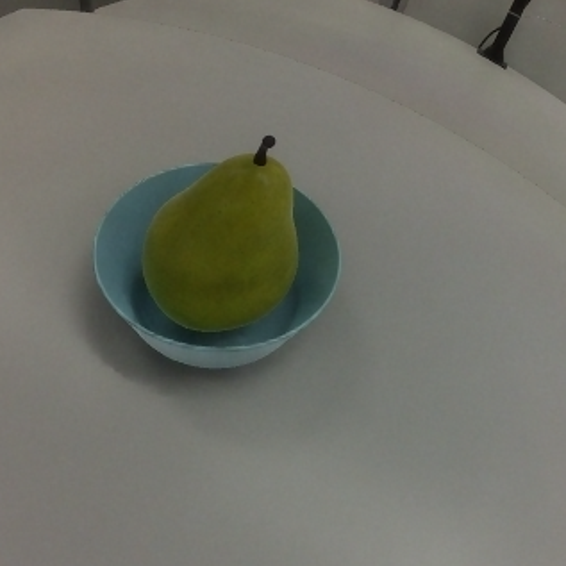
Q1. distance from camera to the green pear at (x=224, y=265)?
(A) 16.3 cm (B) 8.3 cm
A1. A

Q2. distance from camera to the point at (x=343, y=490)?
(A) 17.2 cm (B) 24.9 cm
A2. A

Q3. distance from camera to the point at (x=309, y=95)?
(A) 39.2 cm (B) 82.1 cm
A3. A

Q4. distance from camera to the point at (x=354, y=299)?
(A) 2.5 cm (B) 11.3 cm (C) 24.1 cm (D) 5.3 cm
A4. C

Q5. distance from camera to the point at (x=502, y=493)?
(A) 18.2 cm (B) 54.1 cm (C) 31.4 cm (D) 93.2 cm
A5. A

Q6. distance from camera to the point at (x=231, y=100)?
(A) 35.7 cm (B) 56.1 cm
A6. A

